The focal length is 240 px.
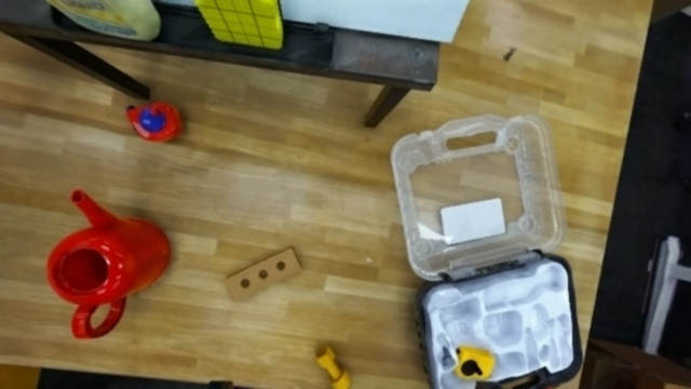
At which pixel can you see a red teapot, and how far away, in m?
[118, 258], 0.293 m

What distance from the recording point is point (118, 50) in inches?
14.26

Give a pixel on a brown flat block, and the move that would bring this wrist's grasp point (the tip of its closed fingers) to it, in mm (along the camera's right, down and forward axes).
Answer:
[293, 262], offset (-88, 39, 292)

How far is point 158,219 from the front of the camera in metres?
0.373

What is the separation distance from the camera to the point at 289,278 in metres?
0.400

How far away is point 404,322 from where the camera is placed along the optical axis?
1.402 feet

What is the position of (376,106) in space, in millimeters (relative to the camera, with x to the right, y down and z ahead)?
(42, -121, 330)

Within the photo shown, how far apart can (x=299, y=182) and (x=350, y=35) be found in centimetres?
23.8

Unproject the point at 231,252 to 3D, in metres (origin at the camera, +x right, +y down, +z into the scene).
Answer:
(-0.183, 0.093, 0.387)

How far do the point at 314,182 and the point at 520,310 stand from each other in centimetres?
40.7

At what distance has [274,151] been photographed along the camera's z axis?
394 mm

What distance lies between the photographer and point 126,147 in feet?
1.199

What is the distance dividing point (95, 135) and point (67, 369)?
1.151 ft

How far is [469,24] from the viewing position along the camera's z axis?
436 mm

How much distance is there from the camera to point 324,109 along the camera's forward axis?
1.325ft

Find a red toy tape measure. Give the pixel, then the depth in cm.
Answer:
(151,123), 34.0 cm

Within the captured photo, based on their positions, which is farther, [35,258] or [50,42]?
[35,258]

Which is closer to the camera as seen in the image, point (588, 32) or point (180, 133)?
point (180, 133)

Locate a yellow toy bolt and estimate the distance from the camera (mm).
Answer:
(343,383), 386 mm

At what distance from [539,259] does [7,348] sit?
0.831m

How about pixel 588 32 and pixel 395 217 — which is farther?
pixel 588 32
